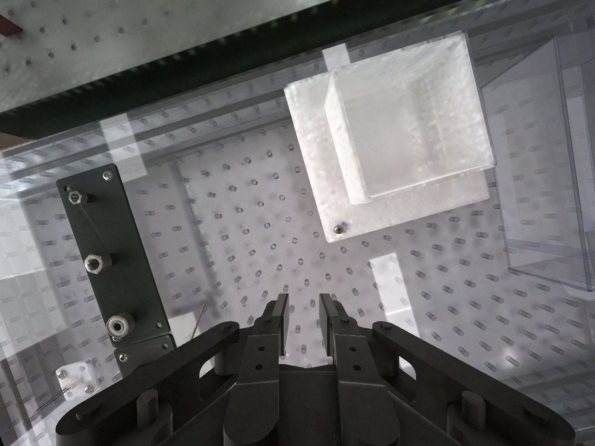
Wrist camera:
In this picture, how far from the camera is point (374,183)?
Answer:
I'd estimate 8.4 inches.
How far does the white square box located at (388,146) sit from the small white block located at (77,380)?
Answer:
I'd say 17.0 inches.
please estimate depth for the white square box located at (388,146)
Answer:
8.3 inches or so.
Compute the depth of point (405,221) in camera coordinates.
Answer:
8.5 inches or so.
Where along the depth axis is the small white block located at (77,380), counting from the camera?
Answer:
Estimated at 9.1 inches.
